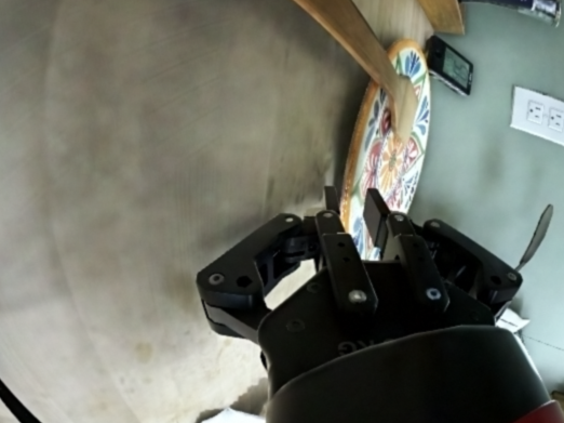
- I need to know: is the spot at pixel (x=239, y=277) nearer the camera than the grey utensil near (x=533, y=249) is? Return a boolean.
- True
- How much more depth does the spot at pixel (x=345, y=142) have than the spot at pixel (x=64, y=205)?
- Depth difference is 120 mm.
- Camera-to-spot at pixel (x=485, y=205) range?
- Its depth is about 319 mm.
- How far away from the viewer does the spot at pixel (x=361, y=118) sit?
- About 155 mm.
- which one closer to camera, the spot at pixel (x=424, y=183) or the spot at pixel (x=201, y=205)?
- The spot at pixel (x=201, y=205) is the nearer one.
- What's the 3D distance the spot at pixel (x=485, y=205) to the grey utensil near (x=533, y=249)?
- ~111 mm
